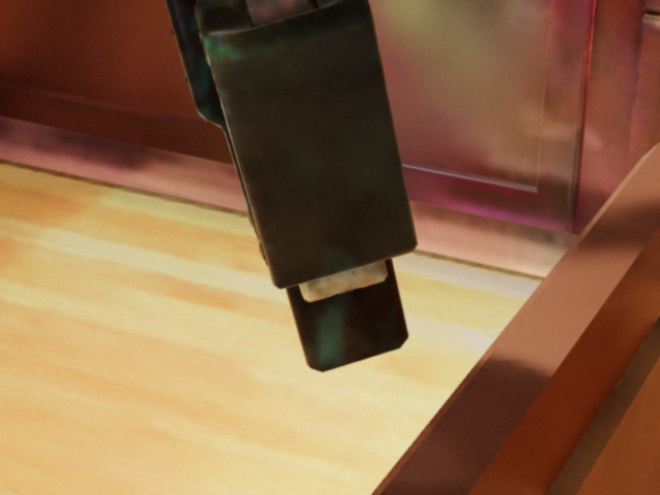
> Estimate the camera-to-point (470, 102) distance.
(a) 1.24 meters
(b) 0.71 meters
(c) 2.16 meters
c
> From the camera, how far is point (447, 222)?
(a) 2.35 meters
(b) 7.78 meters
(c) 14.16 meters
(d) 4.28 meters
a
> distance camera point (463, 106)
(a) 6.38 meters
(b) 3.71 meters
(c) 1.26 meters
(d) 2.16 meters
d
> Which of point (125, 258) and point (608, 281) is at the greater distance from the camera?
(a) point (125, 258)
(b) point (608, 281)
a
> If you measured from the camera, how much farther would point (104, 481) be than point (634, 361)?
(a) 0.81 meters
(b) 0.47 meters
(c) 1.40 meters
c
